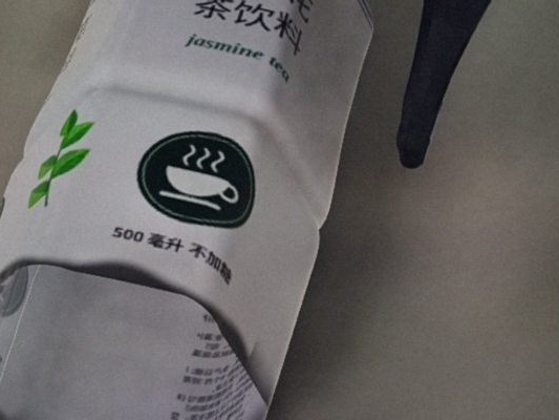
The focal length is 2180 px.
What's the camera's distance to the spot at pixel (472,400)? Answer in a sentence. The picture puts the spot at pixel (472,400) at a depth of 46.9 cm.
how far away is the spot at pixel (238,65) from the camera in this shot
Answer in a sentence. From the viewpoint of this photo, the spot at pixel (238,65) is 44.9 cm away.
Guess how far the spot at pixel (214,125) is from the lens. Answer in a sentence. Along the camera's viewing axis, the spot at pixel (214,125) is 43.6 cm out.
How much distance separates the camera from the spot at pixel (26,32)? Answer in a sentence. The camera is separated from the spot at pixel (26,32) by 54.4 cm.
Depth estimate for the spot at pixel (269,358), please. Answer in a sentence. In camera coordinates, the spot at pixel (269,358) has a depth of 42.5 cm.
